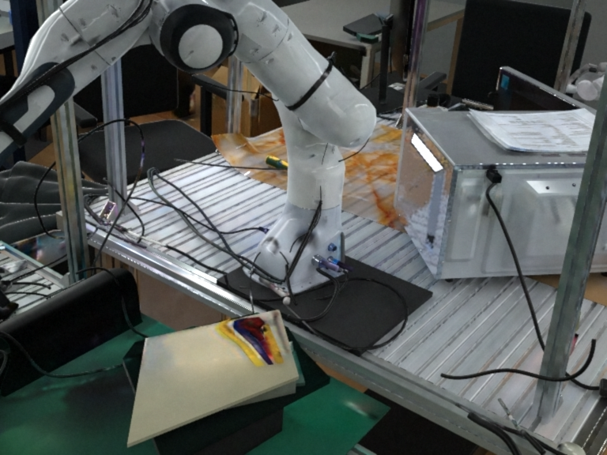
Would you say the spot at (448, 266) or the spot at (294, 56) is farther from the camera?
(A) the spot at (448, 266)
(B) the spot at (294, 56)
A
Can you tell if the spot at (331, 250) is closer to the camera than the spot at (393, 415)?
(A) No
(B) Yes
B
In this picture, how far from the camera is the spot at (383, 446)?
(A) 1.99 m
(B) 3.66 m
A
So how far is the spot at (294, 56) from the spot at (425, 110)?
(A) 0.25 m
(B) 0.13 m
(C) 0.47 m
(D) 0.07 m
C
Does the spot at (396, 90) appear closer to the camera than the spot at (425, 110) in this picture?
(A) No
(B) Yes
A
Measure the spot at (396, 90) to the spot at (448, 266), straight line.
(A) 1.31 m
(B) 2.85 m
(C) 6.22 m
(D) 13.55 m
A
Measure the straight-line distance from the spot at (393, 415) to the spot at (383, 446).
(A) 0.07 m
(B) 0.03 m
(C) 0.13 m
C
